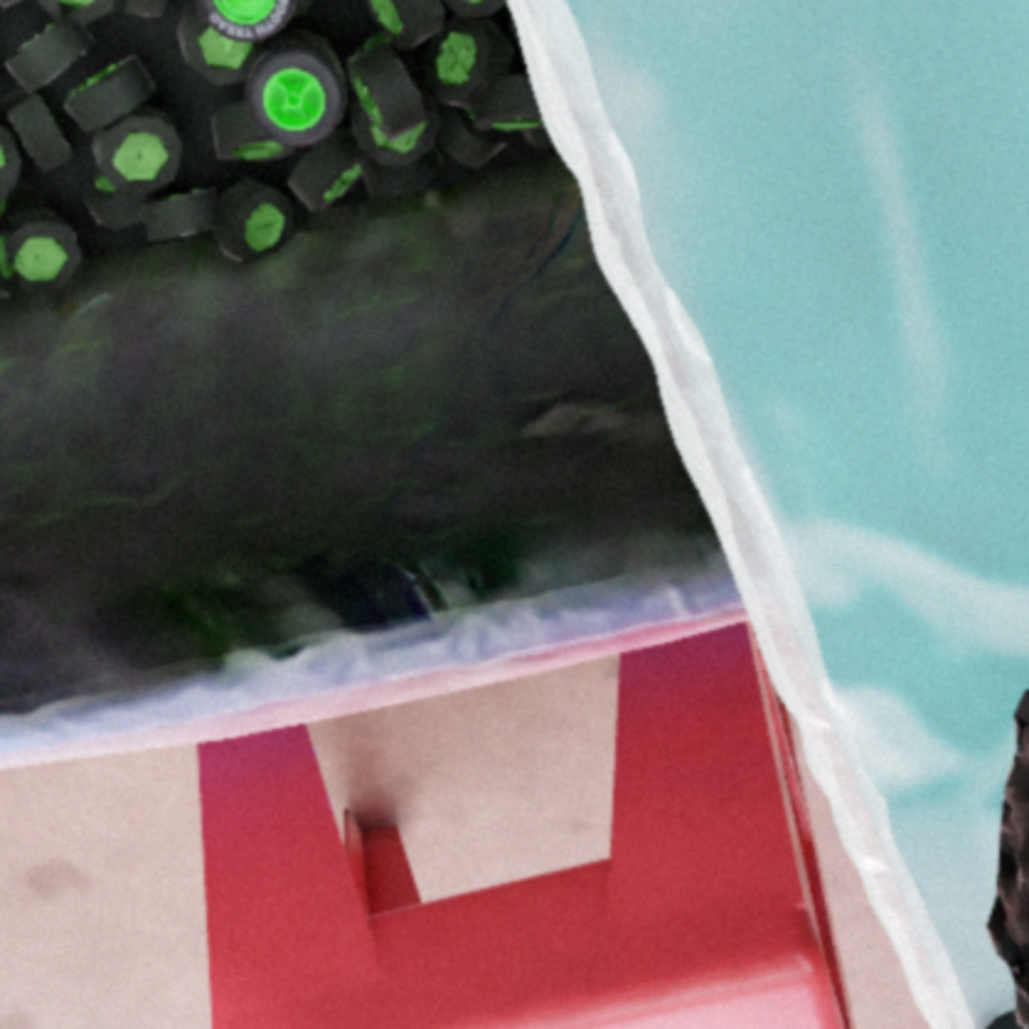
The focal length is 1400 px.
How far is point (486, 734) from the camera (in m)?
1.11
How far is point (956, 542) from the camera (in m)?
0.17
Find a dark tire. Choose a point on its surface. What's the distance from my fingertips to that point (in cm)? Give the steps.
Where the fingertips would meet: at (362, 770), depth ≈ 10.2 cm
Dark tire: at (267, 62), depth ≈ 69.7 cm
Forward = object depth − fingertip depth = 69.7 − 10.2 = 59.5 cm
Right of the fingertips ≈ -3.8 cm
Down from the fingertips ≈ -23.1 cm
Total distance = √(forward² + right² + down²) = √(59.5² + (-3.8)² + (-23.1)²) = 63.9 cm
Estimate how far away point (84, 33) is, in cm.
75.7
